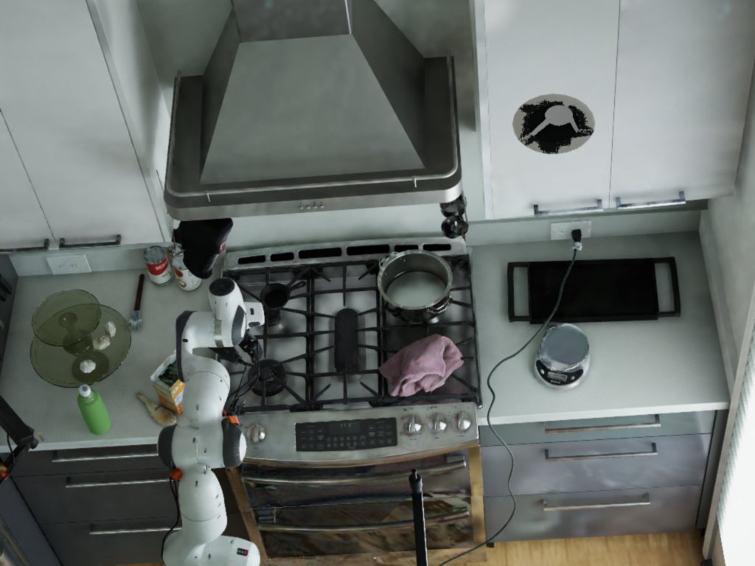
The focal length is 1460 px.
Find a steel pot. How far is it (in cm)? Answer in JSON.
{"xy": [412, 295], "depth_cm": 441.6}
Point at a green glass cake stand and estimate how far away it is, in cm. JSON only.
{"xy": [77, 322], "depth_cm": 424.9}
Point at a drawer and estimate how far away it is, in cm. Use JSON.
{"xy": [644, 461], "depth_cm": 445.8}
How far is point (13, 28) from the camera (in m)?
3.41
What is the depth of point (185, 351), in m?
3.76
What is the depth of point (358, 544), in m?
4.75
